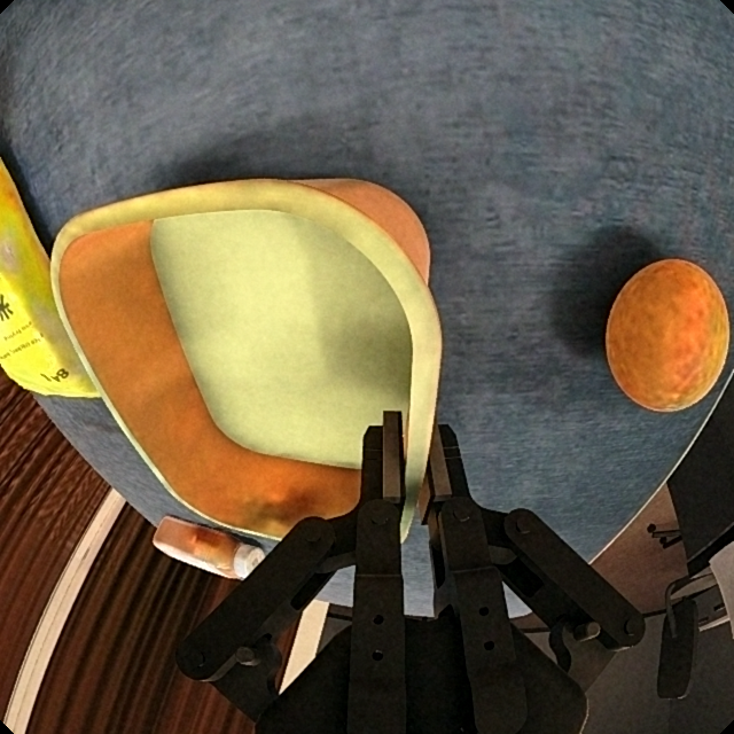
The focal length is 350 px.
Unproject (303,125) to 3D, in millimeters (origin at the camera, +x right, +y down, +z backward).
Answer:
(-20, -78, -93)

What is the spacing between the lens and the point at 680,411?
0.132m

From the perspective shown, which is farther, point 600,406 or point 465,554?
point 600,406

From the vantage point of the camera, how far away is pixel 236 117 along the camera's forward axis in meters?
0.093

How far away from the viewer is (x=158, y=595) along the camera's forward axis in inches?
22.99

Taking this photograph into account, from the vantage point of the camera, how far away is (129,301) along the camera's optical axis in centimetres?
11.5

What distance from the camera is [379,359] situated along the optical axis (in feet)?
0.461

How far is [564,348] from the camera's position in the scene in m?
0.127

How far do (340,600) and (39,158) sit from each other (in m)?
0.658

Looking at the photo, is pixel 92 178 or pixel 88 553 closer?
pixel 92 178

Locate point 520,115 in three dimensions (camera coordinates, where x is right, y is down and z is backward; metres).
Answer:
(0.045, -0.075, -0.079)

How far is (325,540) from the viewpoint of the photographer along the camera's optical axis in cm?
8.6

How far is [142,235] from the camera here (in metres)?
0.112

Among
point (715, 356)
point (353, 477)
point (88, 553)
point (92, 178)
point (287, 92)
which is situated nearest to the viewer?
point (715, 356)

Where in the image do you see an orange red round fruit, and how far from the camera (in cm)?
(677, 342), 7.0 cm

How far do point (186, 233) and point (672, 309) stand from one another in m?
0.163

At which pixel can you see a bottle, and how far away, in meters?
(202, 540), 0.352 meters

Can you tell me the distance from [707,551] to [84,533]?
3.556 feet

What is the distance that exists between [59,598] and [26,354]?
28.67 inches
